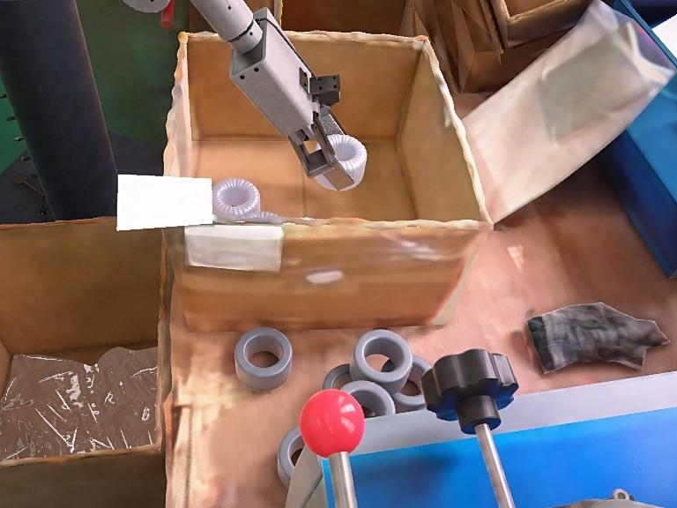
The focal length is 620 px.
more remote of the white bag @ (569, 99) and pixel (180, 78): The white bag @ (569, 99)
distance camera to pixel (275, 388): 0.659 meters
straight-line distance the large carton @ (440, 27) to the white bag @ (569, 99): 0.364 meters
3D distance between pixel (360, 72) and pixel (10, 220): 0.948 meters
sensor-to-large carton @ (440, 27) distance: 1.092 meters
camera depth of pixel (360, 72): 0.813 meters
pixel (10, 220) depth estimate: 1.353 meters
Euclidean distance pixel (25, 492) to pixel (207, 504): 0.209 meters
